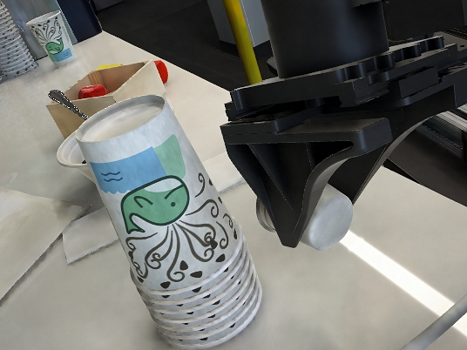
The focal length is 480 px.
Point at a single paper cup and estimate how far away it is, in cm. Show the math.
Position in the image: (41, 28)
Endpoints: (42, 15), (60, 66)
Apparent span = √((60 - 42)² + (66 - 15)²) = 54 px
Physical span ≈ 13.4 cm
Distance from the camera = focal length · physical span / apparent span = 480 · 13.4 / 54 = 119.1 cm
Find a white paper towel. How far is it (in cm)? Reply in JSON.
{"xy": [22, 232], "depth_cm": 56.4}
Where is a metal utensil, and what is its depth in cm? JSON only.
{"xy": [59, 97], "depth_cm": 67.2}
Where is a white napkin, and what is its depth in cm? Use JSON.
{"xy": [92, 233], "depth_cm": 52.0}
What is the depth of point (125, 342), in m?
0.38
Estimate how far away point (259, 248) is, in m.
0.43
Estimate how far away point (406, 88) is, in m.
0.20
